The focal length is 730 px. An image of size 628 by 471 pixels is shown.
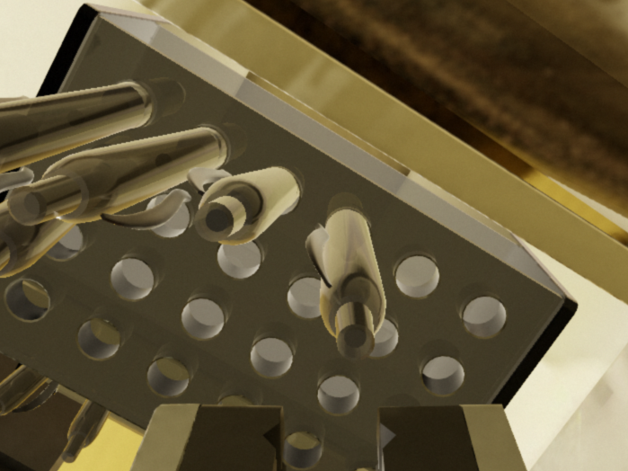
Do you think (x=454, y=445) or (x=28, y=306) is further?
(x=28, y=306)

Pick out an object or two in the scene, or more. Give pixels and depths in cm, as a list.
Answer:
- transparent slender cylinder (353, 322): 9.5 cm

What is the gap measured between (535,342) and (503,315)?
0.011m

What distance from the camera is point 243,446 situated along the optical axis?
3.02 inches

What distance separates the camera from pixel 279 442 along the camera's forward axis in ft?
0.267

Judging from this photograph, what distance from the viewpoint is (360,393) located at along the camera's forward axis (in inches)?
7.53

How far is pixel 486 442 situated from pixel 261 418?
2.5cm

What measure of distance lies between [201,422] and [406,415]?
0.075ft

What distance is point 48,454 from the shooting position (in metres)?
0.594

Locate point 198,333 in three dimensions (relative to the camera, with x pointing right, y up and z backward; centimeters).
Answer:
(-3.0, -2.6, -19.3)

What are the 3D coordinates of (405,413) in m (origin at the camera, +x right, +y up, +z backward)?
(0.010, -0.020, -0.082)

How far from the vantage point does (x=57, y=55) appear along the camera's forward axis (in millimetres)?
172

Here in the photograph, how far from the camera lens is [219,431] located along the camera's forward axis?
79mm

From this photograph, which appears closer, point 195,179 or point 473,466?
point 473,466

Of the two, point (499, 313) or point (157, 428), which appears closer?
point (157, 428)

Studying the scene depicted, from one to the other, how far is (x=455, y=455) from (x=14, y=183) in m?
0.096

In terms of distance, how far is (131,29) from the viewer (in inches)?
7.91

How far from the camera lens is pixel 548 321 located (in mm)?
183
